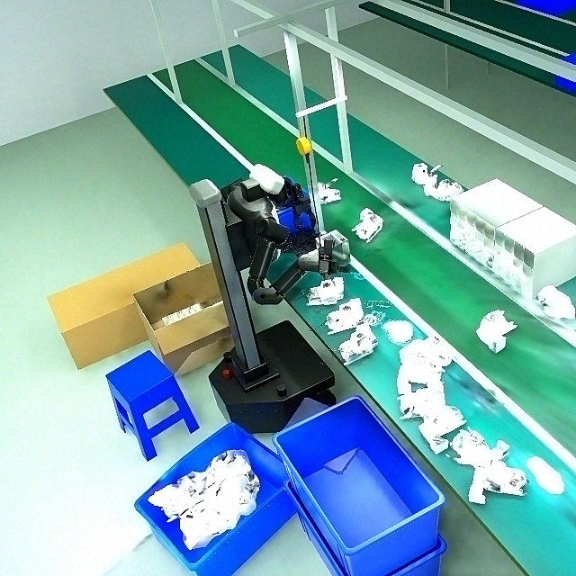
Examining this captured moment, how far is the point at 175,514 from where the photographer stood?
11.600ft

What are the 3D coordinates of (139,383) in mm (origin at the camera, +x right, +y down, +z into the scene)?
(-799, 517, 3972)

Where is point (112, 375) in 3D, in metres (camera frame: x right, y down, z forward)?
(-0.964, 0.483, 4.055)

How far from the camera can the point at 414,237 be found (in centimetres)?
411.7

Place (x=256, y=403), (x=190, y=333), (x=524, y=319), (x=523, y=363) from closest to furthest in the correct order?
1. (x=523, y=363)
2. (x=524, y=319)
3. (x=256, y=403)
4. (x=190, y=333)

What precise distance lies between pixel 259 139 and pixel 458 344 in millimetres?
2553

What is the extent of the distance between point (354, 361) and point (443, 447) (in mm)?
629

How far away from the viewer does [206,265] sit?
4805mm

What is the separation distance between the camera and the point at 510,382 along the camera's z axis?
3.180m

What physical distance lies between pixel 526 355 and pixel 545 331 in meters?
0.187

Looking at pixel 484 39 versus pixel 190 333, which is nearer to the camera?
pixel 484 39

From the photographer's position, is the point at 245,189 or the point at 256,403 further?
the point at 256,403

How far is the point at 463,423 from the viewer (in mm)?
3023

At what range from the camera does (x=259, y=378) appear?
4.042m

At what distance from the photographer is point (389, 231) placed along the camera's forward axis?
4.195 m

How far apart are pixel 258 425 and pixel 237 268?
978mm

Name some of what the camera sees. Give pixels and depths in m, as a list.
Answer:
- white housing (439, 420): 2.952 m
- white housings (218, 493): 3.617 m

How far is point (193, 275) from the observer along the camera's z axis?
4800mm
